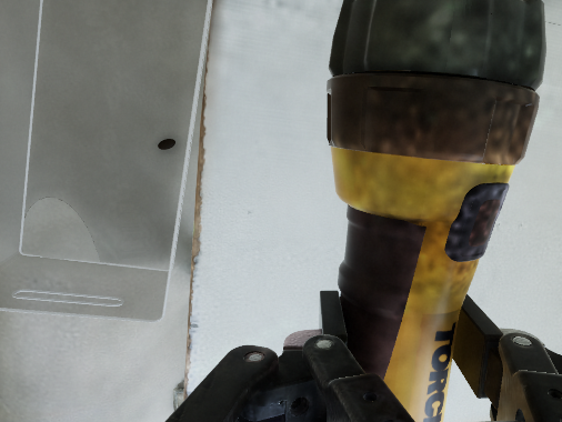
**How far from the surface at x=380, y=325 is the surface at x=422, y=134?
[A] 12.5 centimeters [B] 6.1 centimeters**
B

**Distance between the surface at x=548, y=333 and the surface at x=473, y=56 please
[A] 13.1 centimeters [B] 52.4 centimeters [C] 26.2 centimeters**
C

**Need depth of the surface at x=489, y=188 from the camera.
[A] 11.7 centimeters [B] 20.1 centimeters**
A

**depth check: the surface at x=548, y=333 beyond the surface at x=422, y=134?
[A] No [B] Yes**
B

**For the surface at x=459, y=164 and the surface at x=214, y=51, whose distance to the camera is larger?
[A] the surface at x=214, y=51 [B] the surface at x=459, y=164**
A

**Seen from the camera, which is farther off, the surface at x=380, y=325 or the surface at x=473, y=56?
[A] the surface at x=473, y=56 [B] the surface at x=380, y=325**
B

